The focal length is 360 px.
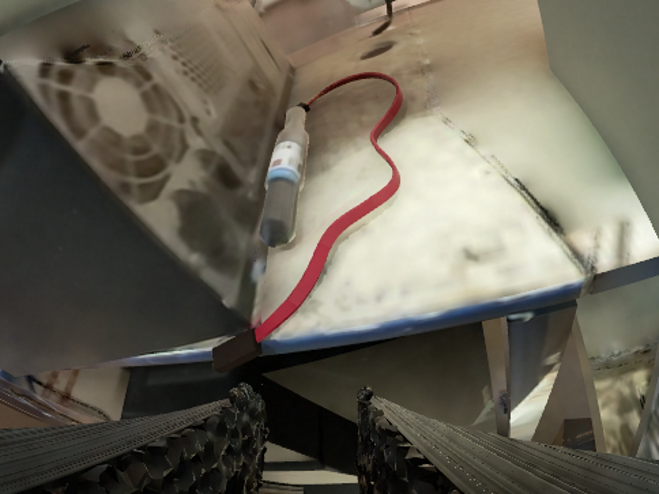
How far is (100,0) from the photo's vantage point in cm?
12.1

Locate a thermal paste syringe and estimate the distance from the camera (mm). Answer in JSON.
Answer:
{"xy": [277, 203], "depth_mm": 201}

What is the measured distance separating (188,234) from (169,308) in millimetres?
44

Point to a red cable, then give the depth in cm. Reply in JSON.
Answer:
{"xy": [221, 355], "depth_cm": 17.0}

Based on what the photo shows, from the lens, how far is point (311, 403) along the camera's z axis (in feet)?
1.169

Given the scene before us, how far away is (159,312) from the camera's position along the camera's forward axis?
0.170m

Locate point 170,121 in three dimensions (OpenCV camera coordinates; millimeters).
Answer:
(-79, -63, 160)

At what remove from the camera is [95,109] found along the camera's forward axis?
0.112 m

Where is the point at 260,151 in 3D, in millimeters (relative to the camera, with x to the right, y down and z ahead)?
(-50, -70, 254)

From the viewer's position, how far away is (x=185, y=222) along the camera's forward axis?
0.492ft

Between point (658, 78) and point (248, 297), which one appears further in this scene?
point (248, 297)

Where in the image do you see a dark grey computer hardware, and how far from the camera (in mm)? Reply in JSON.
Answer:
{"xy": [104, 240], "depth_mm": 131}

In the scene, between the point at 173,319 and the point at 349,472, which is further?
the point at 349,472

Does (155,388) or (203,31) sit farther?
(155,388)

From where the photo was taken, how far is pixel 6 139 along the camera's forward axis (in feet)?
0.302

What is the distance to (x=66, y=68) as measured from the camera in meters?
0.099

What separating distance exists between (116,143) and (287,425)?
27.8 centimetres

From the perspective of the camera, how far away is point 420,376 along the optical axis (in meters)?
0.259

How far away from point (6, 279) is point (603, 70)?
34.5cm

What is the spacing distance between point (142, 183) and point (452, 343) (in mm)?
200
